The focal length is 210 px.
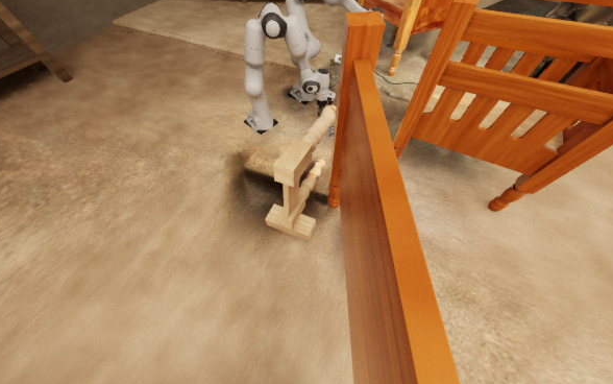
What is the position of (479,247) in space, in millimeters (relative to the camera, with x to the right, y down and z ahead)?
(842, 274, 1052)

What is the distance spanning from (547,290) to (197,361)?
1509 millimetres

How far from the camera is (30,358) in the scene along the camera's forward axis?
0.842 m

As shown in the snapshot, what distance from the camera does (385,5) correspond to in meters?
1.602

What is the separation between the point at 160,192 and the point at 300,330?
1118 millimetres

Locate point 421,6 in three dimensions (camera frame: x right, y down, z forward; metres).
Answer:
(0.771, -1.239, 1.454)

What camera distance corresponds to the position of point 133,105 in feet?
5.828

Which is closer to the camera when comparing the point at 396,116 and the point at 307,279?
the point at 307,279

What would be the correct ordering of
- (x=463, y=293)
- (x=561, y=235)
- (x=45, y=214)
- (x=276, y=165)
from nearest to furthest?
(x=276, y=165)
(x=463, y=293)
(x=561, y=235)
(x=45, y=214)

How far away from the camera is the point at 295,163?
0.702 m

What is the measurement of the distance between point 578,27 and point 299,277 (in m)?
1.213

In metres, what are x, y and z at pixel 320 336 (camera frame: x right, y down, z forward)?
(0.057, 0.593, 0.866)

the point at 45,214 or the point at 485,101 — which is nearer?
the point at 485,101

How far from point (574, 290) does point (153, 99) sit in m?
2.907

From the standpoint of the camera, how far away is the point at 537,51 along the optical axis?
96.8 cm

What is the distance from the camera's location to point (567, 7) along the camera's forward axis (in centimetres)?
124.3

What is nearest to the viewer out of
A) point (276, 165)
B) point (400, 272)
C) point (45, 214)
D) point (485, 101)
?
point (400, 272)

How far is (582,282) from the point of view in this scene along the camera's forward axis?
3.145 ft

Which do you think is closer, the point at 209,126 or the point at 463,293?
the point at 463,293

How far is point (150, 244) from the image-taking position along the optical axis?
3.604 feet

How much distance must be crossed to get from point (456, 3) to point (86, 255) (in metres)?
1.885

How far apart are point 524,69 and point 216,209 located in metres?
1.700

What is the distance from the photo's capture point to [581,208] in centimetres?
115.6
